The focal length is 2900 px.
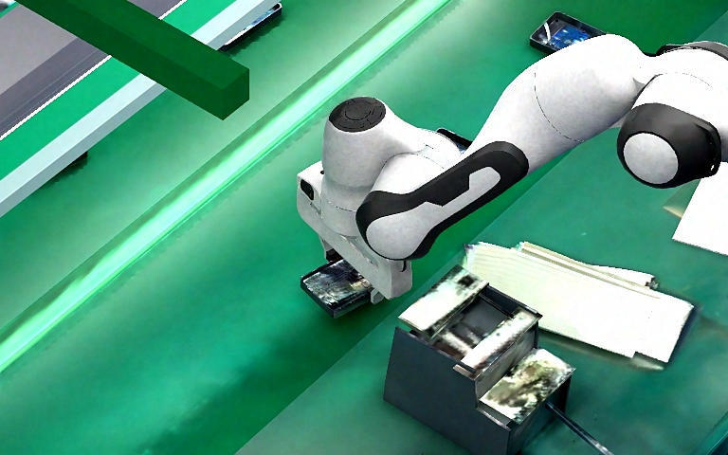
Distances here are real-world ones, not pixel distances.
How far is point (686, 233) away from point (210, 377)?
681mm

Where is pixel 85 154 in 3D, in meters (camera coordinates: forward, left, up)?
(3.978, 0.382, 0.100)

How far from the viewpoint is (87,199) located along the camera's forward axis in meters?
3.93

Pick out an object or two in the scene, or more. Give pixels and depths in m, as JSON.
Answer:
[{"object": "dark grey box", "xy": [474, 333], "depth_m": 3.591}]

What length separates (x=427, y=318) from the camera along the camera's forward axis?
3.57m

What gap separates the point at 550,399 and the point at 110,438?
21.73 inches

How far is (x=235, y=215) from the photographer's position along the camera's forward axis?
12.842 ft

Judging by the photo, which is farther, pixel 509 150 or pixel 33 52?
pixel 509 150

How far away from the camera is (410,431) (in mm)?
3631

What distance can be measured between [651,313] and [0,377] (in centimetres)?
84.6

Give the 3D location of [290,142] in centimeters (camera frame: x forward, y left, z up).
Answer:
(401.9, 10.2, 11.8)

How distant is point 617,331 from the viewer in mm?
3751

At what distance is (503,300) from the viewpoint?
11.828ft

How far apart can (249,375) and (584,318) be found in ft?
1.45

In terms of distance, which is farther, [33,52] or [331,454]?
[331,454]

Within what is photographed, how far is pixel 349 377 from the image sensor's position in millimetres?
3693

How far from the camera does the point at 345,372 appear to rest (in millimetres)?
3700

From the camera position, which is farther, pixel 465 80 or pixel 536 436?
pixel 465 80
